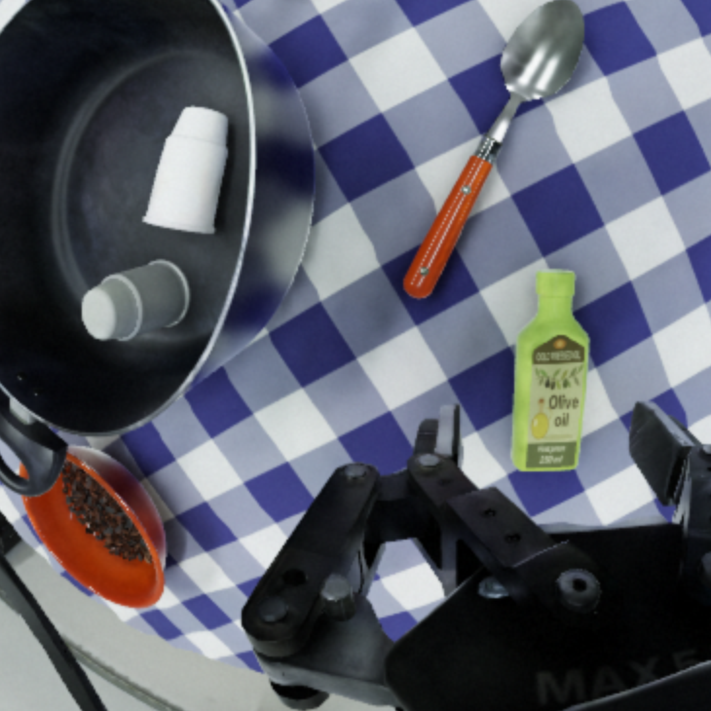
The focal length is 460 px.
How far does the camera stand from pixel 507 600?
2.69 inches

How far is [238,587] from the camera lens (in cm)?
37.6

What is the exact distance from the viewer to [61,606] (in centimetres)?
99.1

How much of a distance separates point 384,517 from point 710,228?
26.5 cm

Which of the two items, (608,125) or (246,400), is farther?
(246,400)

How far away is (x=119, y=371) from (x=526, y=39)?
33.3cm

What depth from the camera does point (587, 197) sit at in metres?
0.229

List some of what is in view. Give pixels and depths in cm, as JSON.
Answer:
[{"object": "green bottle", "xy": [544, 380], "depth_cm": 23.6}, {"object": "red bowl", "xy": [117, 587], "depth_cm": 35.7}, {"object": "black pot", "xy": [36, 248], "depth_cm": 29.2}]

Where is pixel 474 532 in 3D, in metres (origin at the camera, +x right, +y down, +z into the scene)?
(0.021, 0.034, 0.079)

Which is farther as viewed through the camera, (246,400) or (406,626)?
(406,626)

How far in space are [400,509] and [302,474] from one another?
0.728 ft

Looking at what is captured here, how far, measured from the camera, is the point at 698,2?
16.9 cm

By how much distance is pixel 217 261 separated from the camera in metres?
0.283

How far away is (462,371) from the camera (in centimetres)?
27.5

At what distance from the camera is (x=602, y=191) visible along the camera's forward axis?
225mm

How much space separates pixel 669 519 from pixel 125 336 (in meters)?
0.398

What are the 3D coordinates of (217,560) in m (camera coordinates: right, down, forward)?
(-0.129, 0.179, 0.369)

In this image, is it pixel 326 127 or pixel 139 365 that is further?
pixel 139 365
